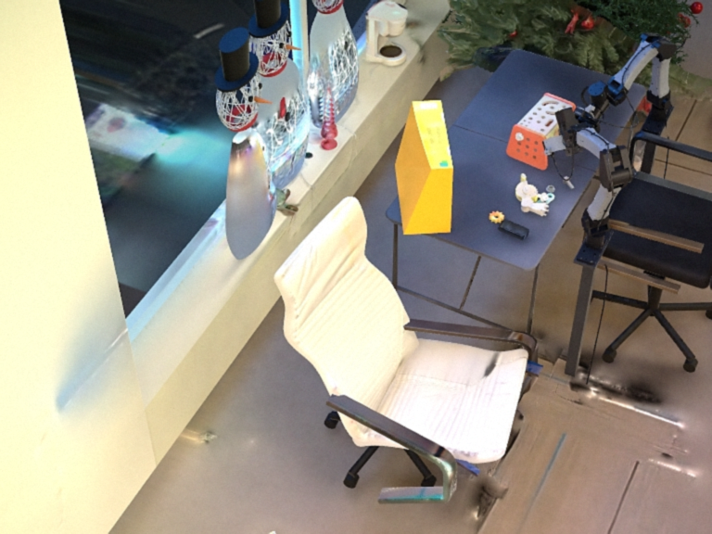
From where the picture was taken, the yellow cardboard box @ column 416, row 184 is about 439 centimeters away.
Out of the black open container @ column 509, row 224 and the white coffee maker @ column 384, row 50, closest to the camera is the black open container.
Looking through the camera, the spot at column 186, row 452 is about 464 centimeters away.
From the lens, the spot at column 643, row 355 is about 495 centimeters away.
Looking through the camera, the red spire ornament @ column 328, row 108 is about 524 centimeters away.
In the real scene, the yellow cardboard box @ column 416, row 184 and the red spire ornament @ column 328, row 108 are separated by 98 centimeters, point to point.
The spot at column 669, row 343 appears at a camera distance of 500 centimeters.
